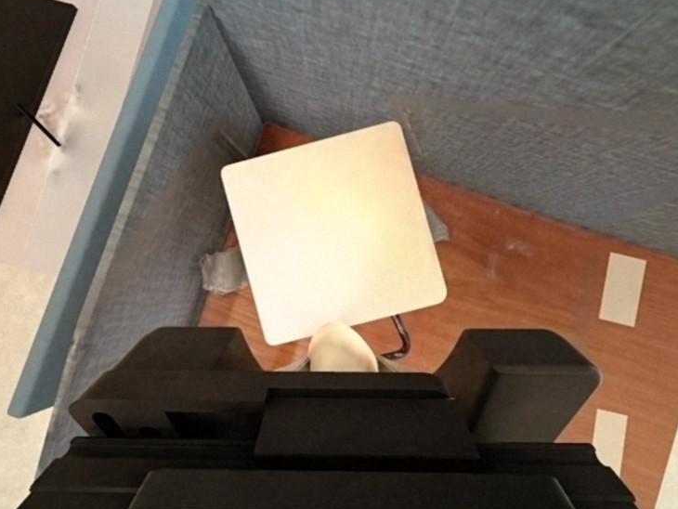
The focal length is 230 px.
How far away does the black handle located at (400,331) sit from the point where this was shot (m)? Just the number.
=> 0.232
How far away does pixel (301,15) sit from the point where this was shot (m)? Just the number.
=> 0.159
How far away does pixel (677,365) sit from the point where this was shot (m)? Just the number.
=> 0.275
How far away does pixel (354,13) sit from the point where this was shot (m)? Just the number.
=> 0.147
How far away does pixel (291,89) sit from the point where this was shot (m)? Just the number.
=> 0.234
